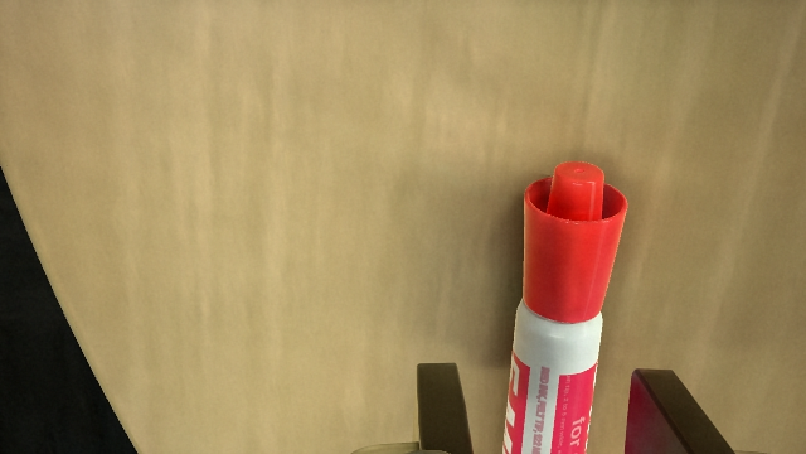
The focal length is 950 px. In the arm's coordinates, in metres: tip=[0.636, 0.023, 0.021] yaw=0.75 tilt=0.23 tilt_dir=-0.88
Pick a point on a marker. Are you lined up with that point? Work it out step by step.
Marker: pixel (553, 421)
Going straight down, the gripper lands at: (530, 365)
Gap right in the image ≈ 0.005 m
Gap up in the image ≈ -0.012 m
Image right, in the arm's axes = (cos(yaw), sin(yaw)) = (cos(0.75), sin(0.75)) = (0.732, 0.682)
Image up, in the arm's axes = (-sin(yaw), cos(yaw)) = (-0.682, 0.732)
Move = gap right × image right + gap up × image up = 0.005 × (0.732, 0.682) + (-0.012) × (-0.682, 0.732) = (0.012, -0.005) m
Target = tip + move = (0.636, 0.023) + (0.012, -0.005) = (0.648, 0.018) m
Distance to move = √(0.012² + (-0.005)²) = 0.013 m
Lined up (within 0.02 m)? 0.013 < 0.02, so yes
